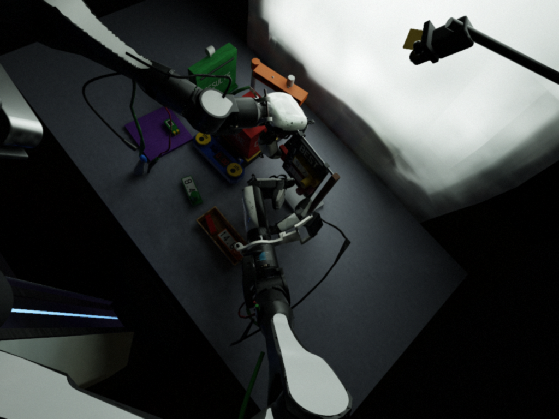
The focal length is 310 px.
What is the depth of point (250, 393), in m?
0.40
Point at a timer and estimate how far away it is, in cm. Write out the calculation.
Pixel: (220, 161)
Opposite edges: (198, 133), (243, 178)
Span in the image = √((243 - 198)² + (178 - 133)²) = 64 px
True span ≈ 16.3 cm
Depth = focal length × true span / span in the image = 310 × 16.3 / 64 = 79.0 cm
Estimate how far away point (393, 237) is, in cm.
80.9
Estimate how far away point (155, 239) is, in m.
0.71
